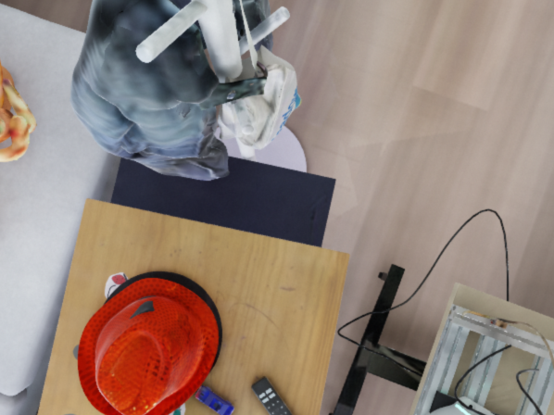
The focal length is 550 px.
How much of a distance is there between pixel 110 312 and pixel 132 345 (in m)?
0.116

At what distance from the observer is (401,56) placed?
200.6cm

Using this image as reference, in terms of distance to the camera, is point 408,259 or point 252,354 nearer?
point 252,354

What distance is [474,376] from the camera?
1198mm

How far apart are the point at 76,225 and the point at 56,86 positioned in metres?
0.402

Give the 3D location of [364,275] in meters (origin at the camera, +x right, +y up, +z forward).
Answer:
(0.300, -0.236, 1.980)

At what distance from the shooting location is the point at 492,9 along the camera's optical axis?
2.026 metres

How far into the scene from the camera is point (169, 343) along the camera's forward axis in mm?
857

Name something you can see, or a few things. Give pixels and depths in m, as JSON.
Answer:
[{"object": "black remote", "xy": [266, 395], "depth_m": 0.993}, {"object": "red hat", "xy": [153, 386], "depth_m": 0.862}]

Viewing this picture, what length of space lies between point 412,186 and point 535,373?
2.871ft

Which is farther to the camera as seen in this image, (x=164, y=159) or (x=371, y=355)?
(x=371, y=355)

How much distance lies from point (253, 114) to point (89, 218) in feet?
1.305

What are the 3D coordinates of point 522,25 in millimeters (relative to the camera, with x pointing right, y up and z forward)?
(858, 645, 2030)

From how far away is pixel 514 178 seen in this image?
79.30 inches

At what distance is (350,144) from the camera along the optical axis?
6.527 feet

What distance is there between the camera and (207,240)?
1.012 metres

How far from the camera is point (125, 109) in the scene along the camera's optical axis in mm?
735
